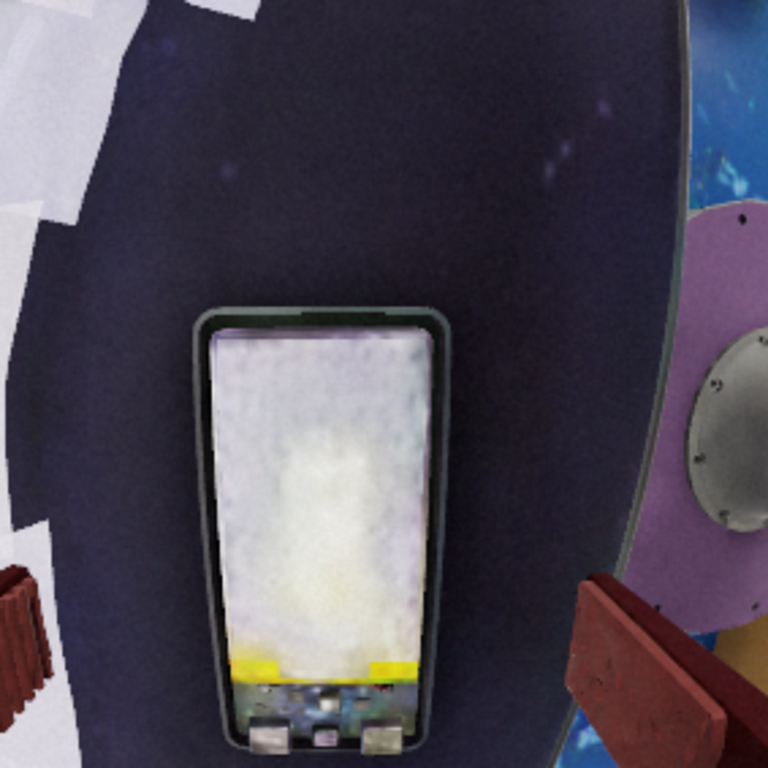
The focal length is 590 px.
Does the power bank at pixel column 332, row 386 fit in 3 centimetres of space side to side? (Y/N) N
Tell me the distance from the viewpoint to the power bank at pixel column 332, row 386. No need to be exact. Relative to the camera, the power bank at pixel column 332, row 386 sits at a depth of 14 centimetres.
